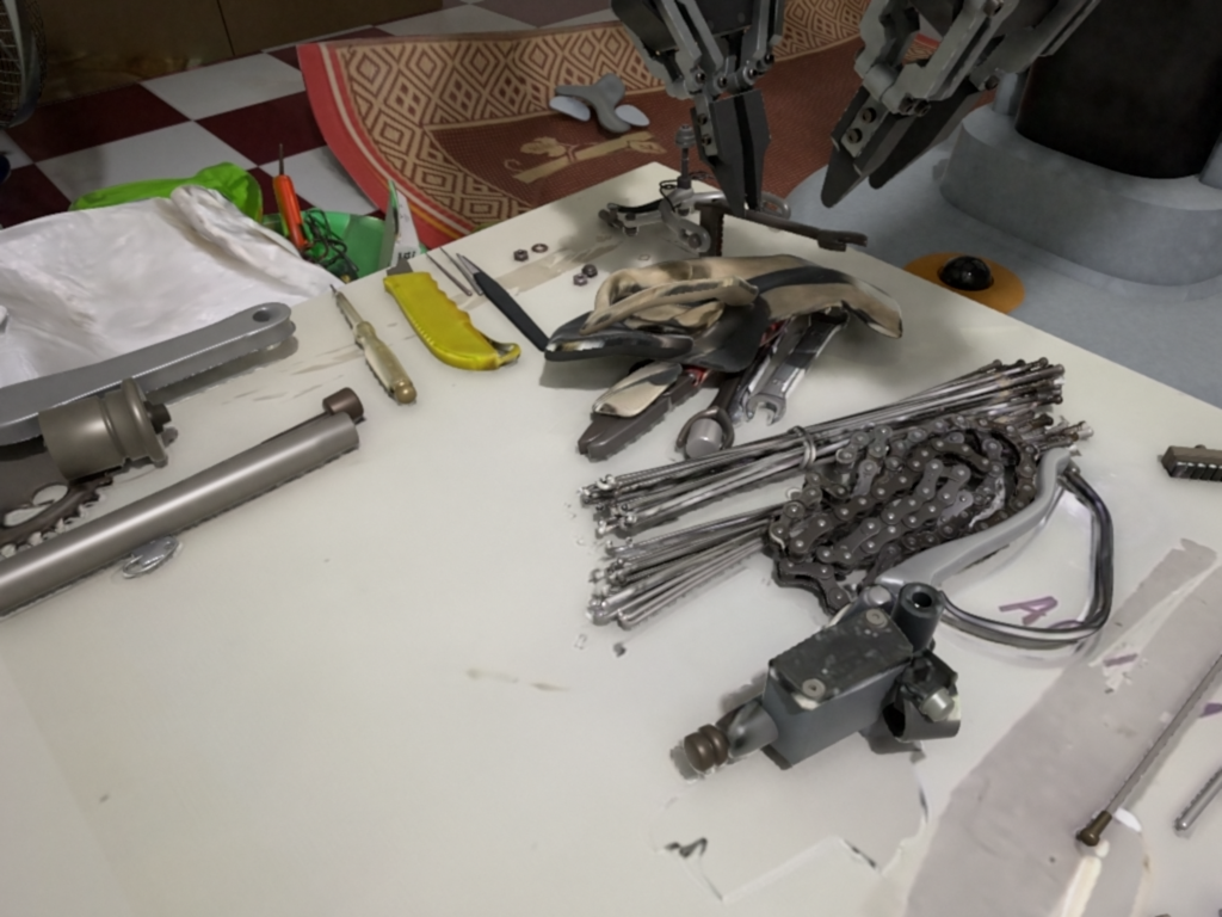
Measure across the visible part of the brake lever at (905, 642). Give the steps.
Real size ≈ 6.5 cm
Opposite edges: (864, 587), (961, 718)
Size in the image = sqrt((961 - 864)^2 + (718 - 587)^2) = 163 px
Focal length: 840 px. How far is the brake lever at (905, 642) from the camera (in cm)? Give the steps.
Depth = focal length * real size / size in the image = 840 * 6.5 / 163 = 33.5 cm
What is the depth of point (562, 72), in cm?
168.9
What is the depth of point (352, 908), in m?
0.295
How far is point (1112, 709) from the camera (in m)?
0.349
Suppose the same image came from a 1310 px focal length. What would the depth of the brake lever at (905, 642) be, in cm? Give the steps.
Depth = focal length * real size / size in the image = 1310 * 6.5 / 163 = 52.2 cm
